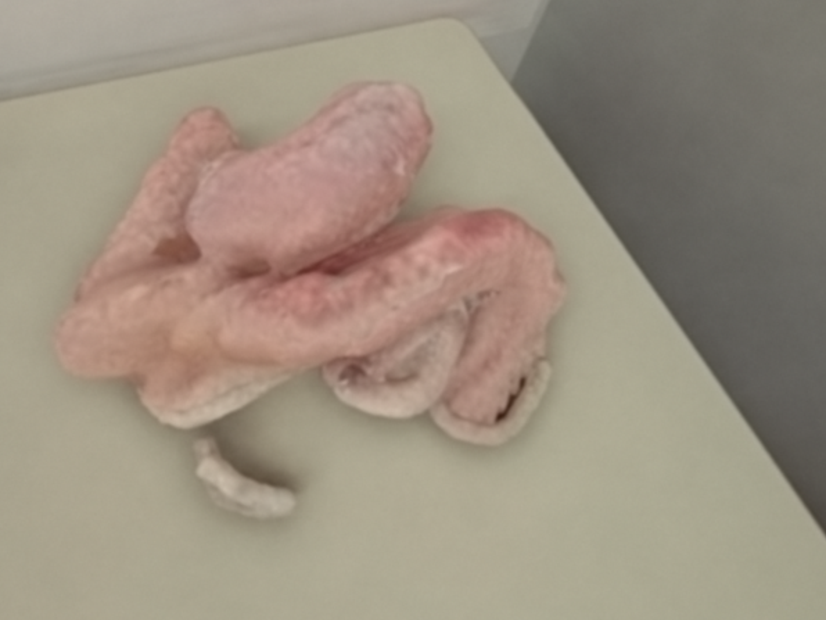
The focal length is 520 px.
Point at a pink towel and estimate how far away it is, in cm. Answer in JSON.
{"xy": [469, 311], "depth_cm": 18.5}
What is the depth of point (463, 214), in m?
0.15
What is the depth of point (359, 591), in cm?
15.8
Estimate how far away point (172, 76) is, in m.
0.23
